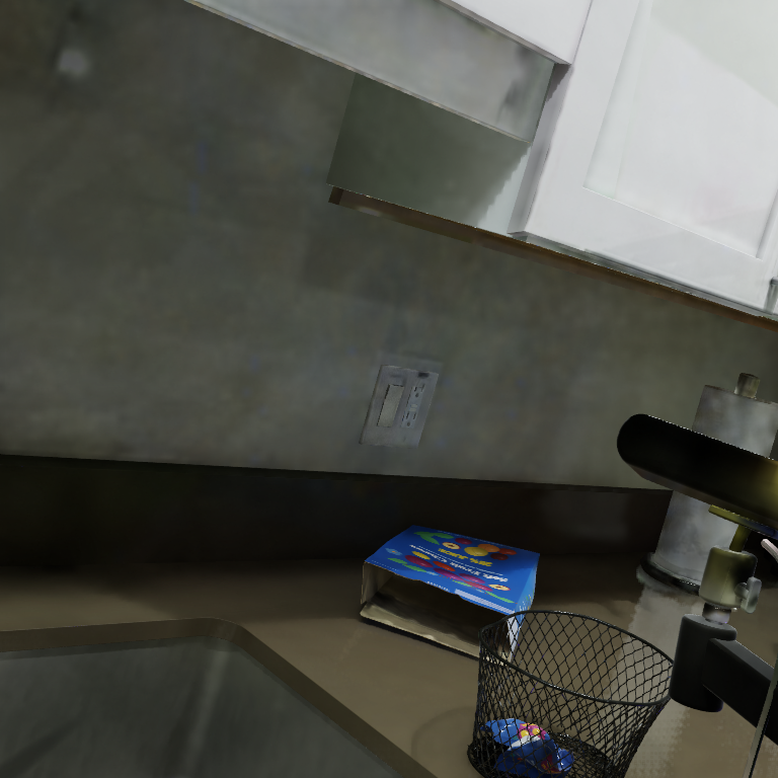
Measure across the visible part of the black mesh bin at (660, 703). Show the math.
Actual size: about 16.8 cm
Edges: (478, 689), (663, 708)
Size in the image = sqrt((663 - 478)^2 + (708 - 689)^2) = 186 px
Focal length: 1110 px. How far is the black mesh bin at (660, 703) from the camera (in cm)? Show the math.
Distance from the camera = focal length * actual size / size in the image = 1110 * 16.8 / 186 = 100.3 cm
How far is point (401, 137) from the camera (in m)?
1.140
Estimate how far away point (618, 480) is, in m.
1.805
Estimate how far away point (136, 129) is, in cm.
104.5
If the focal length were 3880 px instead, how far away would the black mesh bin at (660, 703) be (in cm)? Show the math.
Distance from the camera = focal length * actual size / size in the image = 3880 * 16.8 / 186 = 350.5 cm
